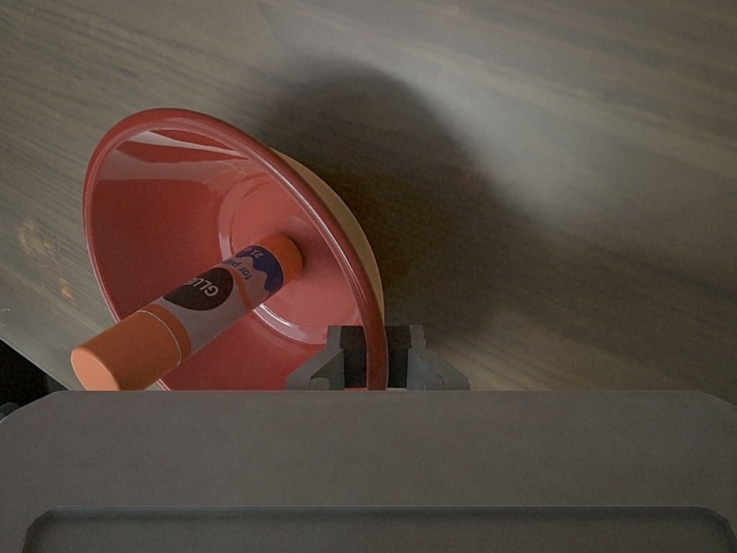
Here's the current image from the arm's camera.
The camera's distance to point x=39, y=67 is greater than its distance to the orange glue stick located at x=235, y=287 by 3.7 in.
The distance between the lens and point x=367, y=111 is 8.1 in.
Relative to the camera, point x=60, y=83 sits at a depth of 11.4 in.
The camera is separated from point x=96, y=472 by 4.3 in.
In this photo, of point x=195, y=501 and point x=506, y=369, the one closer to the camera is point x=195, y=501.
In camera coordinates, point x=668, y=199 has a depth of 6.6 in.
